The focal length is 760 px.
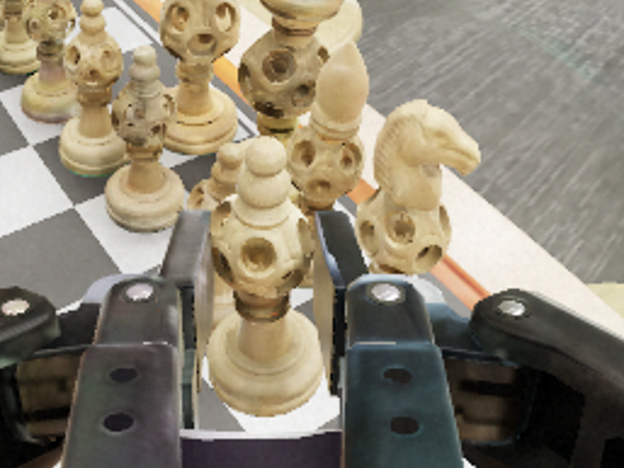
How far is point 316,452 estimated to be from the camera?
0.272ft

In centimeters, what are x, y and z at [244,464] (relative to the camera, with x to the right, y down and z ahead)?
(-0.7, 2.5, 8.0)

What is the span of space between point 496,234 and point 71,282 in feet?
0.577

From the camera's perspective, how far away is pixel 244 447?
83 millimetres

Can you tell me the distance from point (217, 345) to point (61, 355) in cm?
7.0

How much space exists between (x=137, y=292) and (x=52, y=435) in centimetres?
2.6

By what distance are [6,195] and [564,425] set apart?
0.221 meters

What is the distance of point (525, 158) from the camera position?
1975 millimetres

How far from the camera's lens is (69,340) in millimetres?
107

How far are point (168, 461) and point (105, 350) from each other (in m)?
0.022

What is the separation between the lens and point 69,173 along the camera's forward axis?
27.7 cm

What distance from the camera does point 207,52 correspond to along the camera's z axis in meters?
0.265

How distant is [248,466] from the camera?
80 mm

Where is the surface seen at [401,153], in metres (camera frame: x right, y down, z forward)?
(0.023, -0.020, 0.193)

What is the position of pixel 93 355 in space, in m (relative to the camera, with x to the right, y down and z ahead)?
(-0.025, 0.015, 0.086)

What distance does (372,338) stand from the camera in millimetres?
101

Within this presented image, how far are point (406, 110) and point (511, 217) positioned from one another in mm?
1688

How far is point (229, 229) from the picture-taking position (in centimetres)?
14.2
